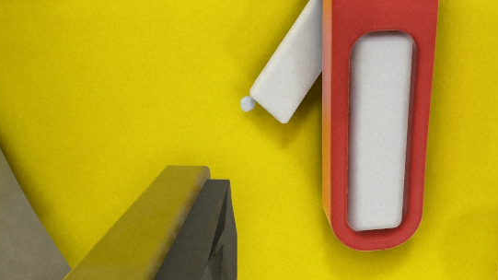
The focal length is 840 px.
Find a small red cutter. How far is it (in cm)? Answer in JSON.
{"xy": [359, 65], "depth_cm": 9.5}
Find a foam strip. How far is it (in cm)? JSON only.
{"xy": [299, 48], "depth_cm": 10.1}
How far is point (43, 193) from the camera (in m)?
0.11
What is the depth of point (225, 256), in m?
0.07
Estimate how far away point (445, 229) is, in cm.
11.4
